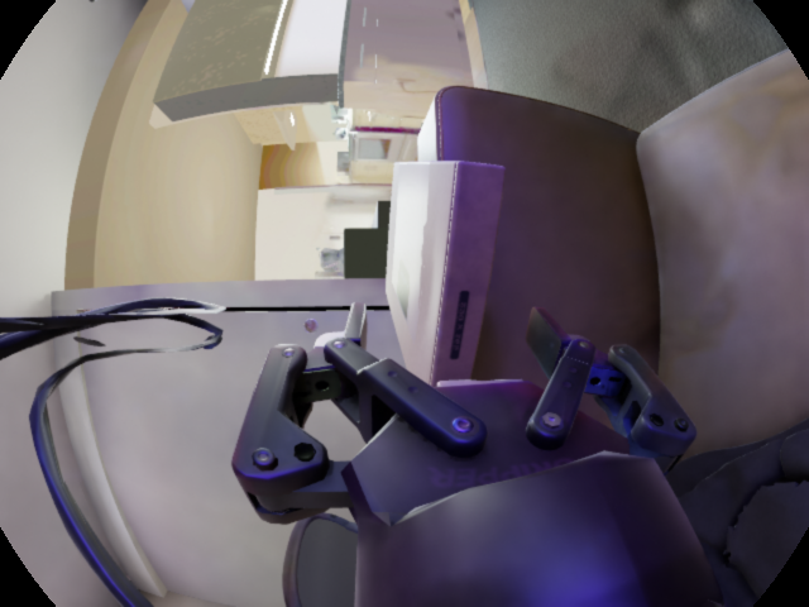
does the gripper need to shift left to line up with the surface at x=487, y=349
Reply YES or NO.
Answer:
NO
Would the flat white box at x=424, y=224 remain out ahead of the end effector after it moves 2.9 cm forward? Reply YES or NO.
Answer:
YES
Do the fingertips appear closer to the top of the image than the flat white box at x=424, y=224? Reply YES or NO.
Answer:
NO.
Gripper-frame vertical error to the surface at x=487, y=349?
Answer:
The up/down move of the end effector in its own frame that lines it up with the surface at x=487, y=349 is 6.9 cm down.
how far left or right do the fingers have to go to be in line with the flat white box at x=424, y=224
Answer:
Looks like 1.0 cm to the left.
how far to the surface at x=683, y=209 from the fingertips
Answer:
The fingertips are 28.3 cm from the surface at x=683, y=209.
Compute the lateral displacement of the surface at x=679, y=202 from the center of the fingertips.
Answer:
26.2 cm to the right to line up with the surface at x=679, y=202.
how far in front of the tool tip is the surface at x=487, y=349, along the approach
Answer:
6.2 cm.
